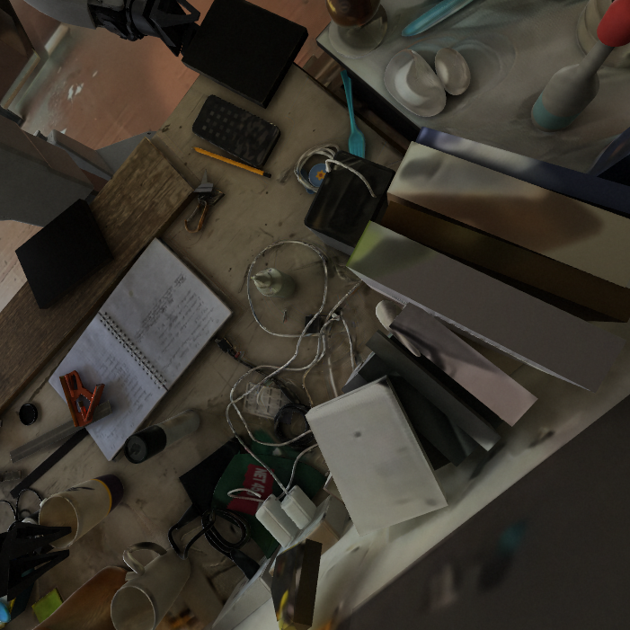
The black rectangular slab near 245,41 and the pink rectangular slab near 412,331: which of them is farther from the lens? black rectangular slab
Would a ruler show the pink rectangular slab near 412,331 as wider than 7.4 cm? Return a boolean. false
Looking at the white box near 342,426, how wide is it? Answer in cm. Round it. 10
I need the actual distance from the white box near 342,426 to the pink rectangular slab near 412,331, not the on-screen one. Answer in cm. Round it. 13
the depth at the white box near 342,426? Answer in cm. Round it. 37
